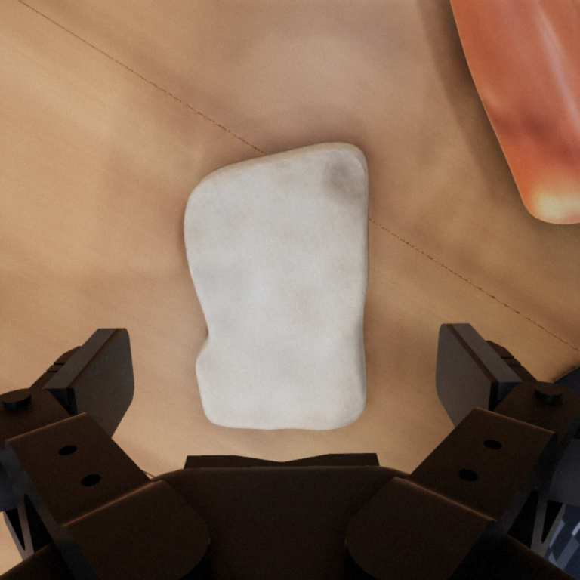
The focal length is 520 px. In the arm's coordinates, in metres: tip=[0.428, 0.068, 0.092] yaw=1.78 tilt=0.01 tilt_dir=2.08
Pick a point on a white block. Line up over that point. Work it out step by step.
White block: at (243, 255)
Going straight down, the gripper lands at: (284, 302)
Gap right in the image ≈ -0.015 m
Gap up in the image ≈ 0.017 m
Image right, in the arm's axes = (cos(yaw), sin(yaw)) = (cos(1.78), sin(1.78)) = (-0.208, 0.978)
Image up, in the arm's axes = (-sin(yaw), cos(yaw)) = (-0.978, -0.208)
Move = gap right × image right + gap up × image up = -0.015 × (-0.208, 0.978) + 0.017 × (-0.978, -0.208) = (-0.014, -0.018) m
Goal = tip + move = (0.428, 0.068) + (-0.014, -0.018) = (0.414, 0.050) m
Length of the move = √((-0.014)² + (-0.018)²) = 0.023 m
Lined up to begin with (within 0.02 m)? 0.023 ≥ 0.02, so no
